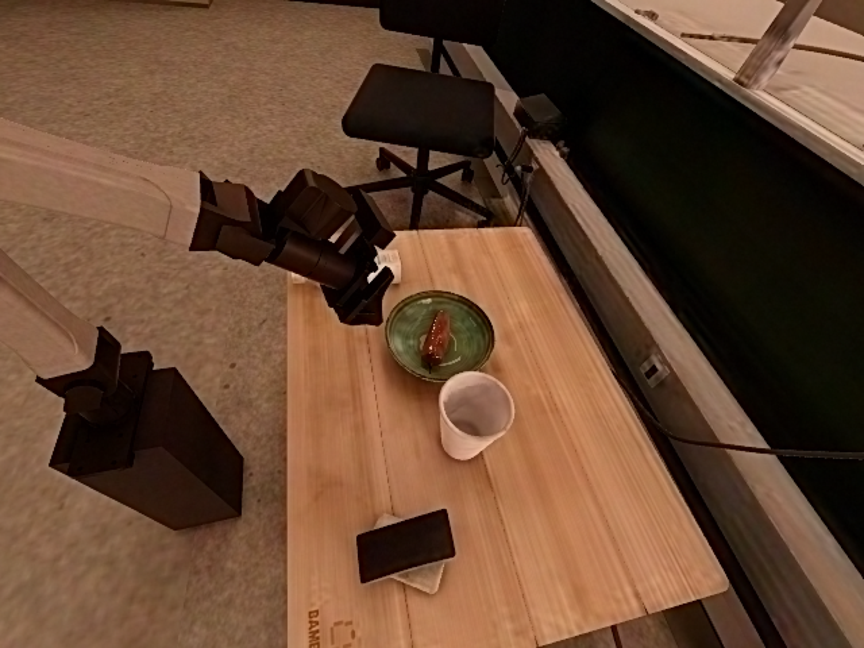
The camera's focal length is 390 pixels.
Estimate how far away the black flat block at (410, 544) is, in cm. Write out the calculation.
Real size ≈ 12.1 cm
Edges: (358, 560), (451, 532)
Size in the image = √((451 - 358)² + (560 - 532)²) = 97 px
Depth = focal length × real size / size in the image = 390 × 12.1 / 97 = 48.6 cm
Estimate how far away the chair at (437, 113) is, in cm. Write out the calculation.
Real size ≈ 49.7 cm
Edges: (347, 109), (495, 117)
Size in the image = √((495 - 347)² + (117 - 109)²) = 148 px
Depth = focal length × real size / size in the image = 390 × 49.7 / 148 = 131.0 cm
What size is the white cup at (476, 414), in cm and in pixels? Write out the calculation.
Real size ≈ 11.3 cm
Edges: (473, 371), (480, 452)
Size in the image = √((480 - 473)² + (452 - 371)²) = 81 px
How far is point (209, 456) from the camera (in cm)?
76.3
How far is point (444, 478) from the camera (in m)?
0.590
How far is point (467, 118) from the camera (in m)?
1.300
